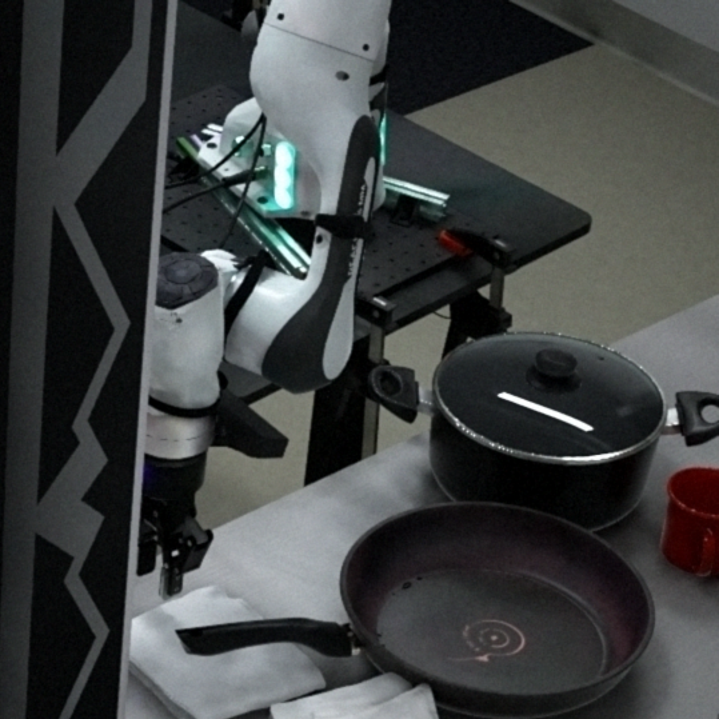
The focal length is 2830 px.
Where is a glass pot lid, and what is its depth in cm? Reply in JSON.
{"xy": [559, 410], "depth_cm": 293.6}
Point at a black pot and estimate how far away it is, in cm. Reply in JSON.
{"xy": [518, 484], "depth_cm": 291.6}
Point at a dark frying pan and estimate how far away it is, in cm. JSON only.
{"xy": [498, 604], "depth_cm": 286.1}
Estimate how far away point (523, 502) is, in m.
2.927
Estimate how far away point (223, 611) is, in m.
2.787
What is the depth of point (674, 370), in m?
3.256
